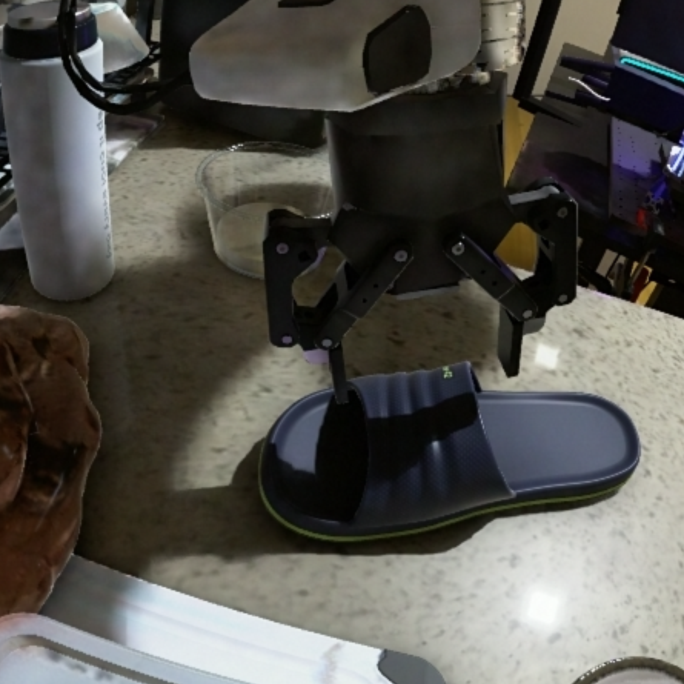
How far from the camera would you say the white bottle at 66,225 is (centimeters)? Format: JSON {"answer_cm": 39.9}
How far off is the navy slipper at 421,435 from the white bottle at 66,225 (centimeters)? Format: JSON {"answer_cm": 28.7}
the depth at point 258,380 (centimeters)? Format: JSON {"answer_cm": 42.2}
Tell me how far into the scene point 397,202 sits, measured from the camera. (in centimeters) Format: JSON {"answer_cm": 22.4}
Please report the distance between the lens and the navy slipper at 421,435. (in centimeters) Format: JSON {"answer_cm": 32.7}
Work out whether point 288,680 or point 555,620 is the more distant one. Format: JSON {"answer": "point 555,620"}
